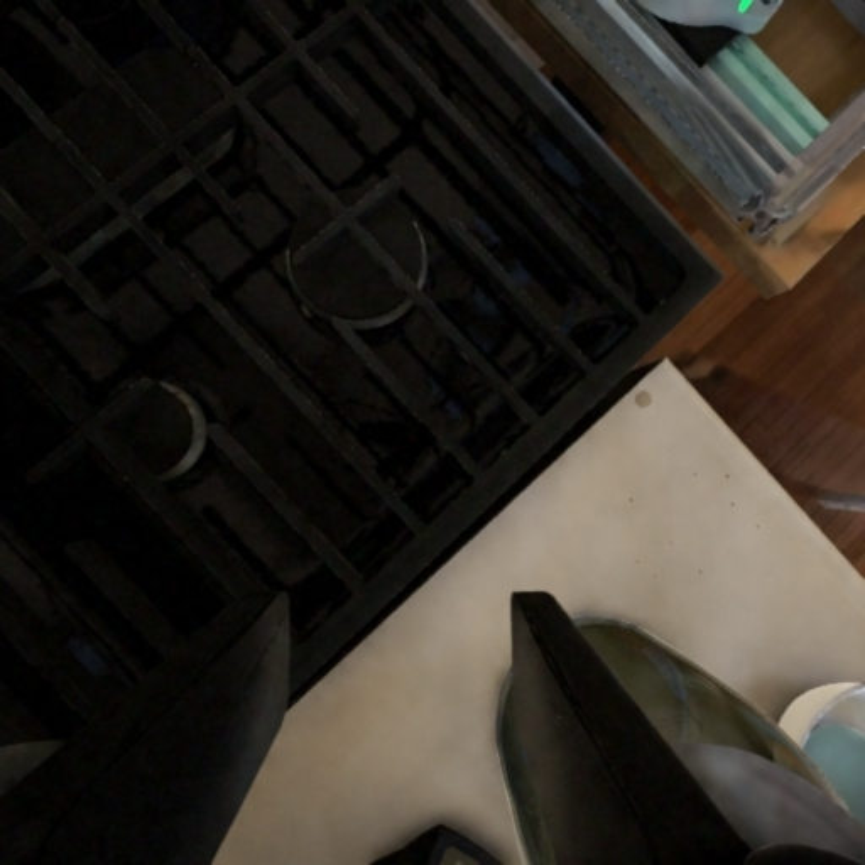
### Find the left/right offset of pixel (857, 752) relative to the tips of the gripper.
right by 11.3 in

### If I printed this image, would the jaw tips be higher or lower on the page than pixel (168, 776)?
higher

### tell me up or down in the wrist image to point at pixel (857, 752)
down

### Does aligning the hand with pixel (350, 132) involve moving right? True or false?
false

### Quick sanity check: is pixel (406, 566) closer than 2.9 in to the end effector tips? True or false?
false

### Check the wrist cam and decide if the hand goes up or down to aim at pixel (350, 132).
up

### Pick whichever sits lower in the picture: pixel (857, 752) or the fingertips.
pixel (857, 752)

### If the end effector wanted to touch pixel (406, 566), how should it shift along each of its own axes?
left by 0.4 in; down by 1.6 in; forward by 5.8 in

